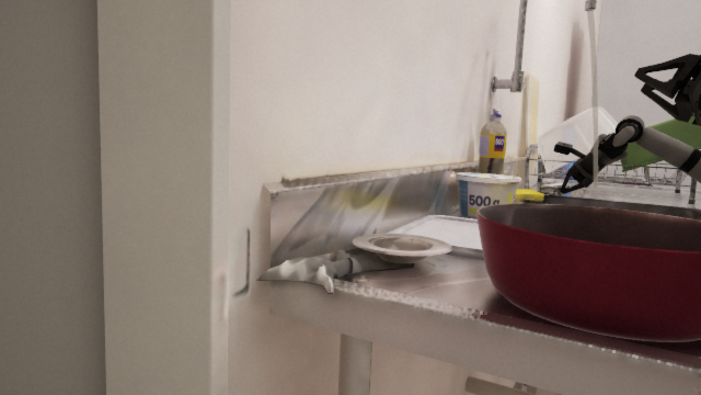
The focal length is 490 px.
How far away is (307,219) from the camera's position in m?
0.556

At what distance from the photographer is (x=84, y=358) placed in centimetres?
57.2

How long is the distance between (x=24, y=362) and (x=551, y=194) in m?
1.308

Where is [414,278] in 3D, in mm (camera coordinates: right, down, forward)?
(70, 88, 539)

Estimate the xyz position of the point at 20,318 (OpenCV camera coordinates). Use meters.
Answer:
(-0.429, 0.157, 0.638)

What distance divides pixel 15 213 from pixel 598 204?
135.3cm

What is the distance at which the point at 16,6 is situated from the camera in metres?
0.575

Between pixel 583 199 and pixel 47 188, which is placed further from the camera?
pixel 583 199

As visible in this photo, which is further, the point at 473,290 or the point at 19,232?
the point at 19,232

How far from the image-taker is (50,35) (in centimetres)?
54.7

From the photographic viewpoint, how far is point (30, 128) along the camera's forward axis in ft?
1.920

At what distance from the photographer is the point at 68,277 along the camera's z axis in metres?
0.573

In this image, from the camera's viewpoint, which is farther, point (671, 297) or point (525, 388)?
point (525, 388)

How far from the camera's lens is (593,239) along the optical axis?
1.900 feet

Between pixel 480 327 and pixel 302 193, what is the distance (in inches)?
9.49

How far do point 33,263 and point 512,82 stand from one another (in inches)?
41.43

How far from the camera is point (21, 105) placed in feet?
1.936
